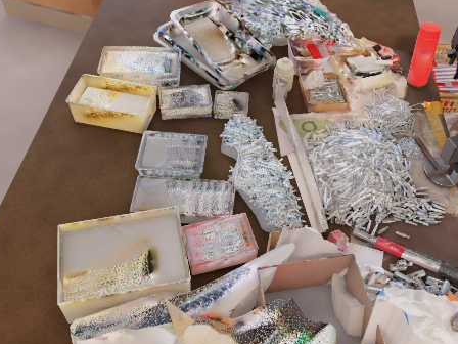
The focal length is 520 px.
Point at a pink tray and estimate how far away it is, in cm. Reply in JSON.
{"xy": [216, 237], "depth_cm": 149.4}
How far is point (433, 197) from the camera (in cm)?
173.5
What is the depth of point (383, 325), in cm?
121.2
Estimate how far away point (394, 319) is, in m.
1.187
